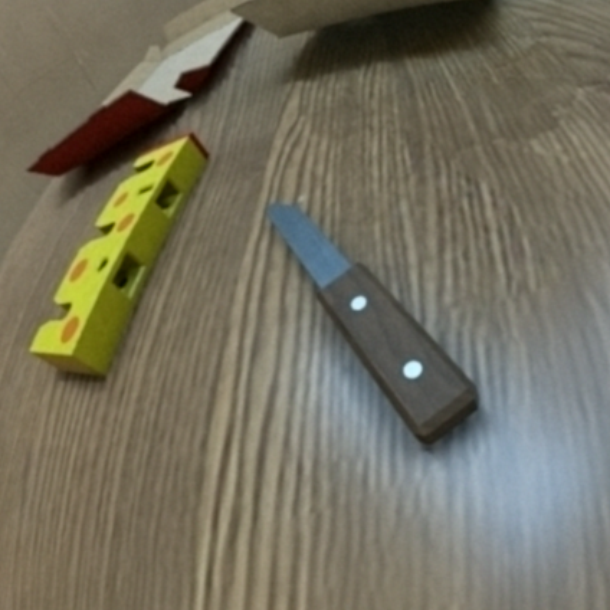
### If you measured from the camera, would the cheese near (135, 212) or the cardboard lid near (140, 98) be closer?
Should be the cheese.

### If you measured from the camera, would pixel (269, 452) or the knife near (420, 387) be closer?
Should be the knife near (420, 387).

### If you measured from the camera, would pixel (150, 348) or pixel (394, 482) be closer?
Should be pixel (394, 482).

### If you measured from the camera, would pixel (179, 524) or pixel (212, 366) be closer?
Should be pixel (179, 524).

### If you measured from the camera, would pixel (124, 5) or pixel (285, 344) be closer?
Should be pixel (285, 344).

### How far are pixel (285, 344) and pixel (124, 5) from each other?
The distance is about 823mm.

